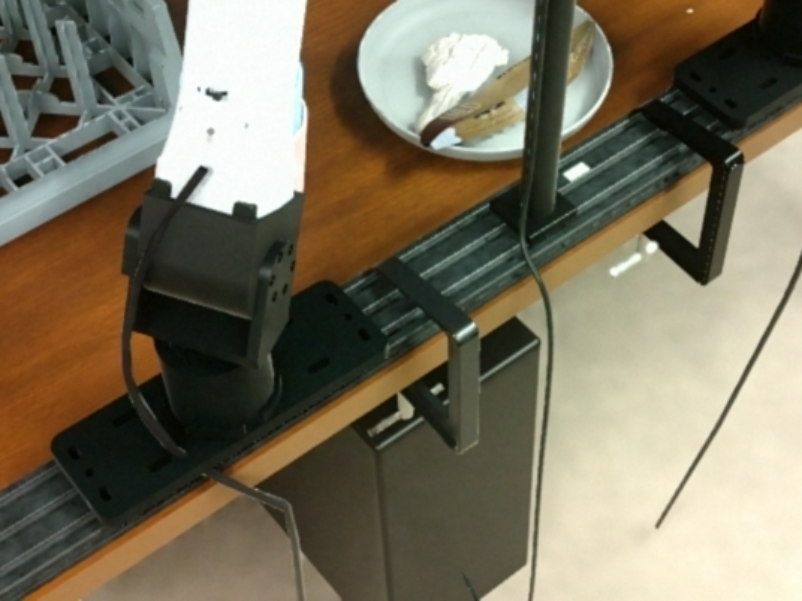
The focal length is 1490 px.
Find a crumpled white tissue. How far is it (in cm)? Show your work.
Position in the image: (475, 62)
Endpoints: (422, 61), (505, 65)
Size in pixels = sqrt((505 - 422)^2 + (65 - 61)^2) = 83 px
Physical size ≈ 6.1 cm
Distance = focal length * physical size / size in pixels = 1490 * 6.1 / 83 = 109.5 cm
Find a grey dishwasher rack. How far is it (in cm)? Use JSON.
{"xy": [141, 20], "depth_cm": 102.6}
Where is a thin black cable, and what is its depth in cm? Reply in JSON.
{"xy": [525, 205], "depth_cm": 95.0}
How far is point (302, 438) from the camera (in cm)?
91.0
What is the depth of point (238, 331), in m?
0.817
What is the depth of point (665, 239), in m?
1.104
